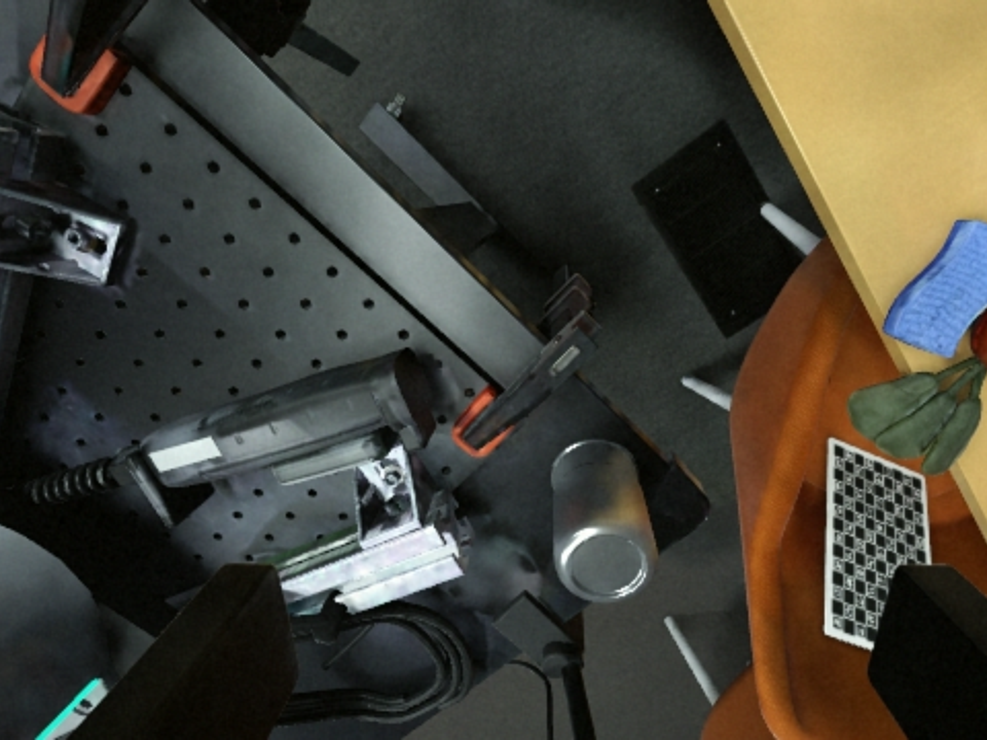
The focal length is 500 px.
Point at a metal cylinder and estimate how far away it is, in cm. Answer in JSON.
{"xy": [619, 566], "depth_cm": 25.1}
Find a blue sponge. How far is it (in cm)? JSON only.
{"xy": [948, 301], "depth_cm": 42.9}
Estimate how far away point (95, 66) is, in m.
0.234
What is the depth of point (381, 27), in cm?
102.6
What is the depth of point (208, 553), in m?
0.345
